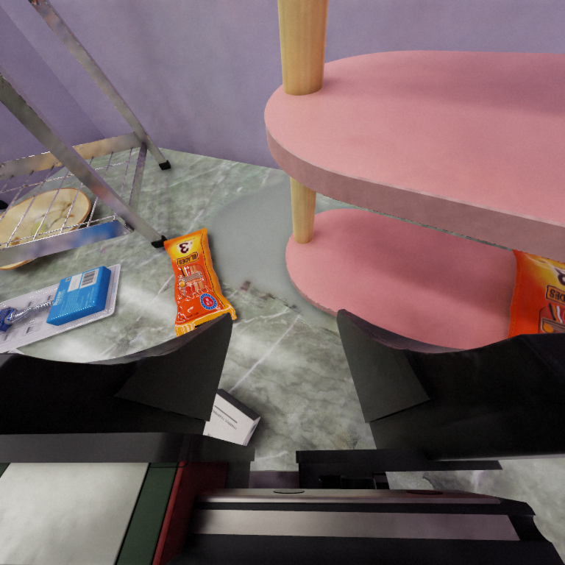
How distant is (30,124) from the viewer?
0.19m

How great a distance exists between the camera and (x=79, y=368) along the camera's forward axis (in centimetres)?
4.7

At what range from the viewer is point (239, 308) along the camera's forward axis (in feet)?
0.90

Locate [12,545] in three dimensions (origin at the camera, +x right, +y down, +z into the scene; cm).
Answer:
(-3.0, 2.9, 2.1)

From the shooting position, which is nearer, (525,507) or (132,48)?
(525,507)

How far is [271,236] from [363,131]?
0.23 m

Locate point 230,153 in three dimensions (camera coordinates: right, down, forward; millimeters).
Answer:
(-127, -317, 469)

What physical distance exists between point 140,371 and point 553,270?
0.37 metres

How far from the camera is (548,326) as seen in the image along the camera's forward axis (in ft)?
0.60

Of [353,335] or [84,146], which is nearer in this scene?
[353,335]

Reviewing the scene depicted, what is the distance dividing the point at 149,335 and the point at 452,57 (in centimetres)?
41.7

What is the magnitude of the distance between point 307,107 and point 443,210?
0.367 ft

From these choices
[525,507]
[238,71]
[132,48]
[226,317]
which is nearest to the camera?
[525,507]

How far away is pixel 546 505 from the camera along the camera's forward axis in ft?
0.53

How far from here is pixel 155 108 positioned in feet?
1.47

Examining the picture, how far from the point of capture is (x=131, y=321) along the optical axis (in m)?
0.28

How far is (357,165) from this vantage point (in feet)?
0.31

